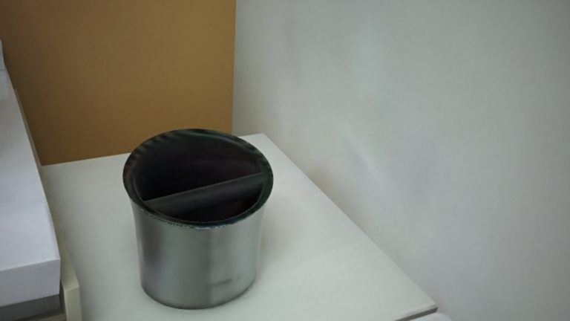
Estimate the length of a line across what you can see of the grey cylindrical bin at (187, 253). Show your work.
True span ~ 15.5 cm
Edge pixels: (137, 251), (258, 256)
Span in the image = sqrt((258 - 137)**2 + (256 - 251)**2) = 121 px
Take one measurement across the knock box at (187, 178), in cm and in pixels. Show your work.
True span ~ 18.7 cm
Edge pixels: (122, 178), (272, 178)
Span in the image = 272 - 122 = 150 px
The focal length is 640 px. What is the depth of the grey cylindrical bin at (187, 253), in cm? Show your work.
Depth = focal length * true span / span in the image = 640 * 15.5 / 121 = 82.0 cm
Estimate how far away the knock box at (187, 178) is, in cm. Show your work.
Depth = focal length * true span / span in the image = 640 * 18.7 / 150 = 79.8 cm
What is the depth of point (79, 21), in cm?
119.7
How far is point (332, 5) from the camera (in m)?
0.982
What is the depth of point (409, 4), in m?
0.814
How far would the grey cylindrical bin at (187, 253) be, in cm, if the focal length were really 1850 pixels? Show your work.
Depth = focal length * true span / span in the image = 1850 * 15.5 / 121 = 237.0 cm
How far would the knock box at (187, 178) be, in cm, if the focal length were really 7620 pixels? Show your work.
Depth = focal length * true span / span in the image = 7620 * 18.7 / 150 = 950.0 cm
